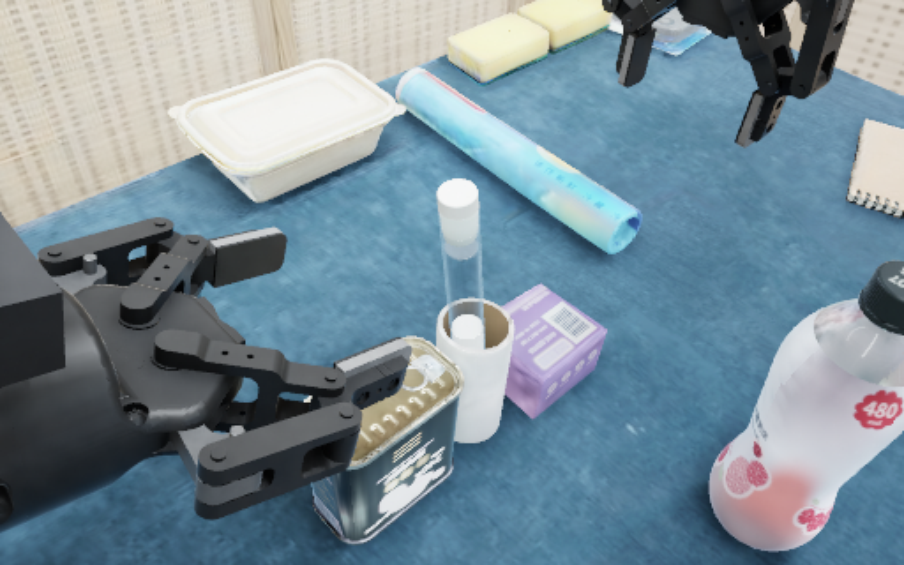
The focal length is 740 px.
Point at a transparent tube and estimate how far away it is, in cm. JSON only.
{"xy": [459, 244], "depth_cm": 37.1}
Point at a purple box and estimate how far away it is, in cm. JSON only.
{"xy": [537, 362], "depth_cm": 49.5}
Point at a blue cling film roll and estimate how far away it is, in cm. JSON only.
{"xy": [459, 129], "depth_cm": 71.9}
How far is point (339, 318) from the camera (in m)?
0.576
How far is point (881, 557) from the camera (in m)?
0.458
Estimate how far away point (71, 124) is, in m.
1.012
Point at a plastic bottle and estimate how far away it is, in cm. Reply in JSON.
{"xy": [767, 505], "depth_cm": 41.9}
